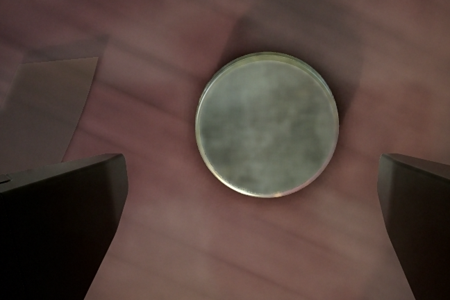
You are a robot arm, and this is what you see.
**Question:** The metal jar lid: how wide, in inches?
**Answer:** 1.7 inches

